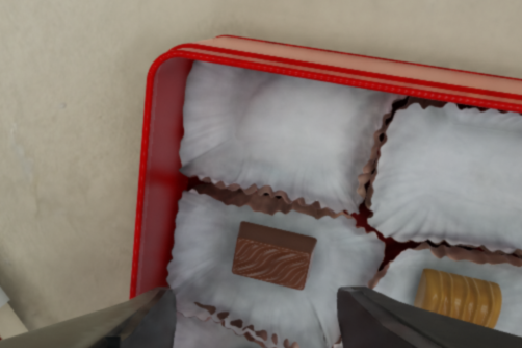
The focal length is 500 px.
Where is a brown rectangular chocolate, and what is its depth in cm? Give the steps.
Pixel: (294, 264)
Endpoints: (235, 247), (311, 264)
Apparent size = √((311 − 235)² + (264 − 247)²) = 78 px
Physical size ≈ 3.4 cm
Distance from the camera = focal length × physical size / apparent size = 500 × 3.4 / 78 = 21.8 cm
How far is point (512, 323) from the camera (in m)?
0.219
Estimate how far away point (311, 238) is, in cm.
22.3
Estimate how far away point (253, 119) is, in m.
0.217
